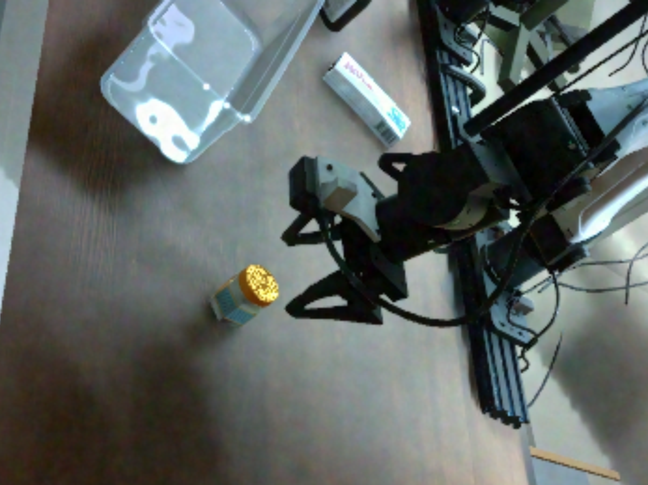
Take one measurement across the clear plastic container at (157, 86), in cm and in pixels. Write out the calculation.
Physical size: about 13.8 cm
Opposite edges: (151, 9), (269, 95)
Size in pixels = sqrt((269 - 151)^2 + (95 - 9)^2) = 146 px
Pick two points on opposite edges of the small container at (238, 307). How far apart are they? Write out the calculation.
Physical size: about 4.0 cm
Opposite edges: (221, 285), (248, 320)
Size in pixels = sqrt((248 - 221)^2 + (320 - 285)^2) = 44 px
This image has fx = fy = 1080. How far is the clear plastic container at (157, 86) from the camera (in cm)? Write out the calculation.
Distance from the camera = focal length * physical size / size in pixels = 1080 * 13.8 / 146 = 102.1 cm
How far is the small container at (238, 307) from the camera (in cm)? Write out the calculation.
Distance from the camera = focal length * physical size / size in pixels = 1080 * 4.0 / 44 = 98.2 cm
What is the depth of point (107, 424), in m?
0.83
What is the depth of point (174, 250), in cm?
98.9
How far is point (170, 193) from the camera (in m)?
1.03
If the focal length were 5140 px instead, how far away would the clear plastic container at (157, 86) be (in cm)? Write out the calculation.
Distance from the camera = focal length * physical size / size in pixels = 5140 * 13.8 / 146 = 485.8 cm
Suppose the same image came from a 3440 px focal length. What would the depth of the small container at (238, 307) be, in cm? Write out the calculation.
Distance from the camera = focal length * physical size / size in pixels = 3440 * 4.0 / 44 = 312.7 cm
